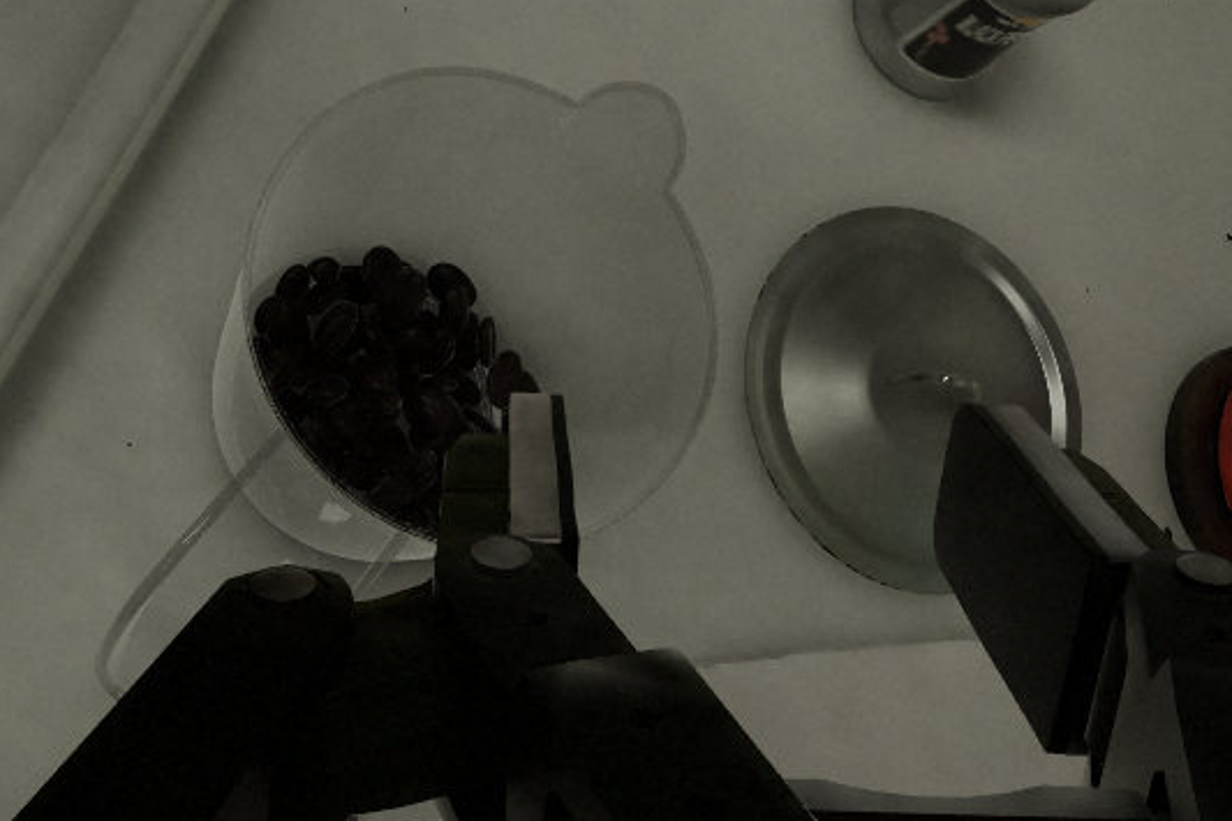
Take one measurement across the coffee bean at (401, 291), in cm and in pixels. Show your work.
Actual size ≈ 1.3 cm
Edge pixels: (387, 321), (413, 268)
Size in pixels = √((413 - 387)² + (321 - 268)²) = 59 px
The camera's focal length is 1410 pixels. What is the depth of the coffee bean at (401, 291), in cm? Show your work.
Distance = focal length × actual size / size in pixels = 1410 × 1.3 / 59 = 31.1 cm
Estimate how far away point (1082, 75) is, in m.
0.394
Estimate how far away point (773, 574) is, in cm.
32.9
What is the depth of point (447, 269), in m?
0.302
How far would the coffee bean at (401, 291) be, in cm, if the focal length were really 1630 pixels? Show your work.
Distance = focal length × actual size / size in pixels = 1630 × 1.3 / 59 = 35.9 cm
